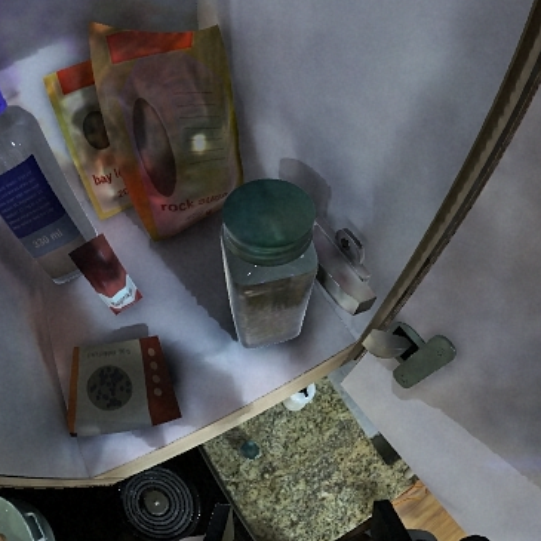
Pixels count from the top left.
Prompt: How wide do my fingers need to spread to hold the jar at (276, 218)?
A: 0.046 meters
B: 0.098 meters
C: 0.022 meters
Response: A

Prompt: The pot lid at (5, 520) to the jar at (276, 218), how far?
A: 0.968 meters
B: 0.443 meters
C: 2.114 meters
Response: A

